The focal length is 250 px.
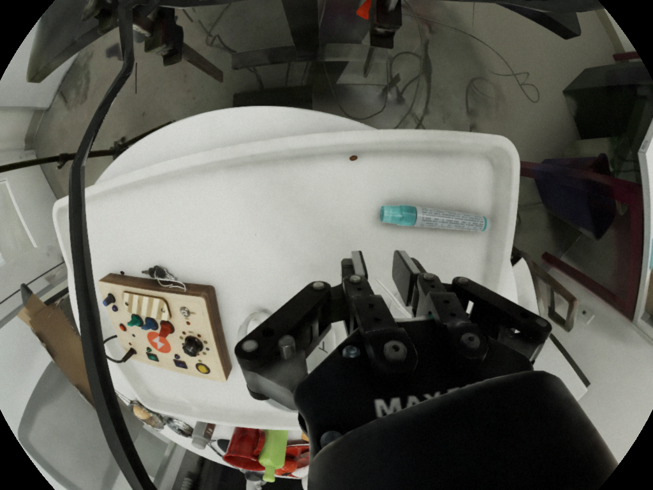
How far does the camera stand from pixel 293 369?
7.8 centimetres

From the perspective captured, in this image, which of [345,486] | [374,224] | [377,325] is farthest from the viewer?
[374,224]

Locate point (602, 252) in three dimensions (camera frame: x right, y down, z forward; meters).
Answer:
(1.488, 0.043, 0.768)

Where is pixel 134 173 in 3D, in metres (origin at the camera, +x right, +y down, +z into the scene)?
(-0.211, -0.079, 0.213)

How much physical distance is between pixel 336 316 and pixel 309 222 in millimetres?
155

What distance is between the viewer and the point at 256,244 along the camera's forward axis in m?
0.270

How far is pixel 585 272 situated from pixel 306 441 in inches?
58.21

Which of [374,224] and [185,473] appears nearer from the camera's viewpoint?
[374,224]

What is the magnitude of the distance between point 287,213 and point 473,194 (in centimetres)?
21.0

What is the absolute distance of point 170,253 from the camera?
0.273 metres

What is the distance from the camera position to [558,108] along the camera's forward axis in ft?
2.611

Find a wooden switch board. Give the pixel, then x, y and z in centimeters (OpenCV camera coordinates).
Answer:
(157, 336), at (-23.8, 12.8, 28.2)

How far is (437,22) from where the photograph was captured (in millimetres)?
706

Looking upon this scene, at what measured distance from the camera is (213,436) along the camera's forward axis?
0.441 meters

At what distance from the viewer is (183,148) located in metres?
0.235

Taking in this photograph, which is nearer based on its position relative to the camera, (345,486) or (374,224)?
(345,486)

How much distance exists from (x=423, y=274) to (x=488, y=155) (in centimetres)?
20.5

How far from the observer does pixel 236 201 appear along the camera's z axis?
253 millimetres
